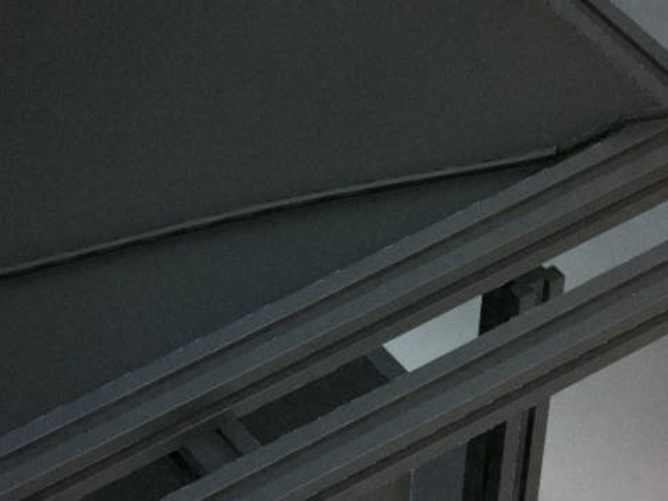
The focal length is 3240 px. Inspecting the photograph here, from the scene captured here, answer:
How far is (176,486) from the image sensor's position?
1.75 metres

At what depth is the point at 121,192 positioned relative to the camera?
162.8 centimetres

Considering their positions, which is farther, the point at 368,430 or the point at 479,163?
the point at 479,163

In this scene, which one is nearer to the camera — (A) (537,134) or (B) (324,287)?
(B) (324,287)

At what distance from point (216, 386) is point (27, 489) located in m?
0.10

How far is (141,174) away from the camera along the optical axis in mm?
1638

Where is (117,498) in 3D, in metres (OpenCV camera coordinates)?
(-0.116, 0.133, 1.737)

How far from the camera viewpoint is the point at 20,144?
165.1 centimetres

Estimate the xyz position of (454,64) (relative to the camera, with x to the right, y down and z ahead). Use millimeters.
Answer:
(63, -98, 1705)

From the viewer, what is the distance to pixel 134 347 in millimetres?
1554

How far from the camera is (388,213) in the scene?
1625mm

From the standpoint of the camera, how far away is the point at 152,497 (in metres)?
1.74

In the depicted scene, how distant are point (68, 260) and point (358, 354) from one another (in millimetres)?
151

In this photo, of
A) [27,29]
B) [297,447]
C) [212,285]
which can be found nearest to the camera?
[297,447]

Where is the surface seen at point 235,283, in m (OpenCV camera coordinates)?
(-0.048, 0.016, 1.587)

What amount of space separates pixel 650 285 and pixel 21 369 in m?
0.30

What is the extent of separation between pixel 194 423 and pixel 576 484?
0.98m

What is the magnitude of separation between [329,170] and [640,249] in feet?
3.35

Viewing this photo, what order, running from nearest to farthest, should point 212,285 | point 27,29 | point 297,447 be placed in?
point 297,447 → point 212,285 → point 27,29

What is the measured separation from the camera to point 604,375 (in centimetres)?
253.5

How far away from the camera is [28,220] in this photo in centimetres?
161.2

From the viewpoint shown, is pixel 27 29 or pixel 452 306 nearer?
pixel 452 306

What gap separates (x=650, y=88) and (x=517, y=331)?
0.22 meters
